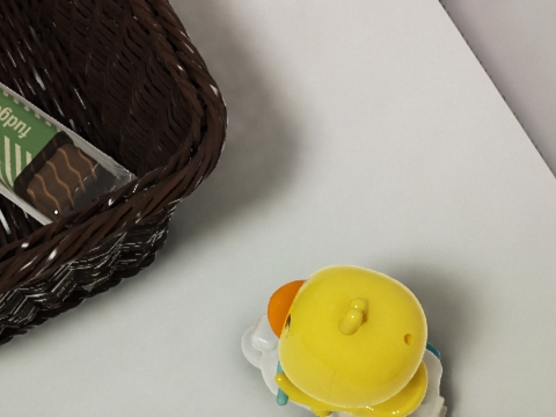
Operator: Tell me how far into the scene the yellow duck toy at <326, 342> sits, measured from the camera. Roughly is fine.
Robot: Roughly 32 cm.
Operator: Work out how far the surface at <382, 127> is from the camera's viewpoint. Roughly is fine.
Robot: Depth: 48 cm.
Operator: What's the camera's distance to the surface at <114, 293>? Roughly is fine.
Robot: Looks like 45 cm.
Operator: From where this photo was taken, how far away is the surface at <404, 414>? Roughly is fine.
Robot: About 37 cm.
